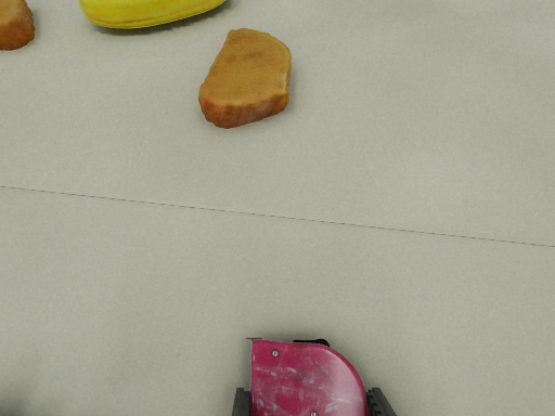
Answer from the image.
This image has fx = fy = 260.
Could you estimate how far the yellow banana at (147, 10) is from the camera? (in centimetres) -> The camera is 28.3 cm from the yellow banana at (147, 10).
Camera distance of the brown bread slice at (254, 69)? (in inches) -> Looks like 9.5 in.
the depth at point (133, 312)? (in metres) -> Around 0.156 m.
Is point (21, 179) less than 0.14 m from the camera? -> Nope
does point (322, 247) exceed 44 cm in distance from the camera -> Nope
